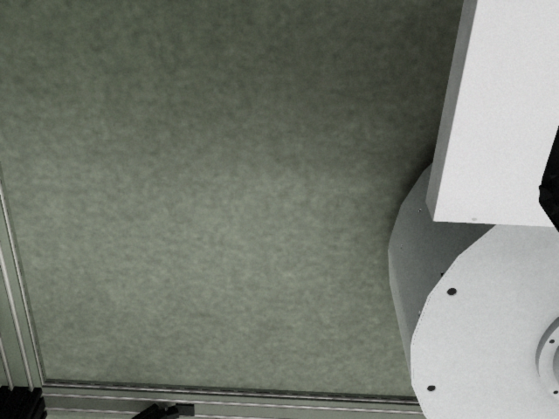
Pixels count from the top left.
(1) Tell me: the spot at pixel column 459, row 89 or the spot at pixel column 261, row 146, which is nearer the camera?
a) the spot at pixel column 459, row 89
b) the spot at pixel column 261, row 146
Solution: a) the spot at pixel column 459, row 89
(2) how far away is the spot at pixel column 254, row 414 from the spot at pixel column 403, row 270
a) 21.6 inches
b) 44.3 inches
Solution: a) 21.6 inches
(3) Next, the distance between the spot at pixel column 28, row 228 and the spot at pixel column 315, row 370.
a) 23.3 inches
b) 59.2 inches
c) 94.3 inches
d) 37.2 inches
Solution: a) 23.3 inches
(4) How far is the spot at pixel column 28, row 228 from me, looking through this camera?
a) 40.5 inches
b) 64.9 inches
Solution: a) 40.5 inches
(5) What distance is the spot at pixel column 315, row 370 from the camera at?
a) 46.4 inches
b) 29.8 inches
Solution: a) 46.4 inches
